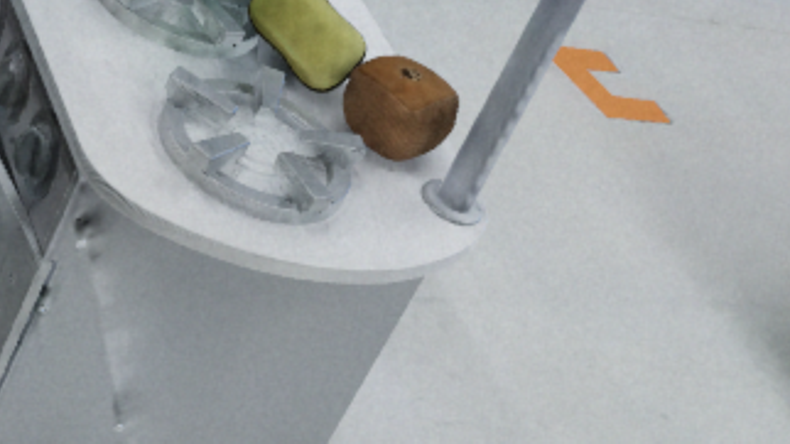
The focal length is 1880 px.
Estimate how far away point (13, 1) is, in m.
1.28
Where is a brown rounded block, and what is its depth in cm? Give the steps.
Position in the image: (425, 109)
Opposite edges: (358, 65), (439, 145)
Size in the image = √((439 - 358)² + (145 - 65)²) = 114 px
Physical size ≈ 7.8 cm
Distance = focal length · physical size / size in the image = 1880 · 7.8 / 114 = 128.6 cm
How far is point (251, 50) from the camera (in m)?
1.33
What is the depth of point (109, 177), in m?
1.14
